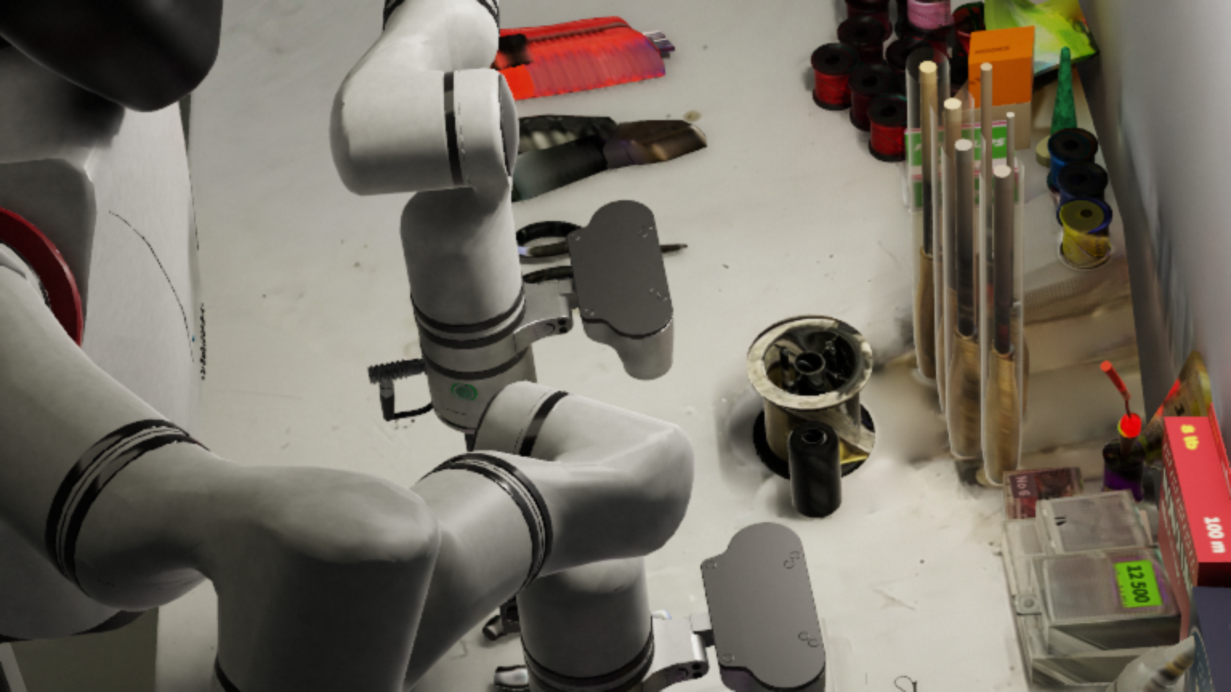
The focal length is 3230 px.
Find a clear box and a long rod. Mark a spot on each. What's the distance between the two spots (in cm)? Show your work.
Clear box: pixel (1076, 611), depth ≈ 177.1 cm
Long rod: pixel (996, 425), depth ≈ 185.9 cm
Gap across the image ≈ 10.5 cm
Depth gap = 185.9 − 177.1 = 8.8 cm
Distance = √(gap across the image² + depth gap²) = √(10.5² + 8.8²) = 13.7 cm
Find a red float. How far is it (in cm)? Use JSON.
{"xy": [1132, 430], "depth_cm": 182.9}
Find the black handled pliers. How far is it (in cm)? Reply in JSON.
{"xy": [581, 146], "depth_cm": 211.9}
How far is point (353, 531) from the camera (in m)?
1.11
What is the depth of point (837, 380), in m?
1.89
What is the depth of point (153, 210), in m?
1.49
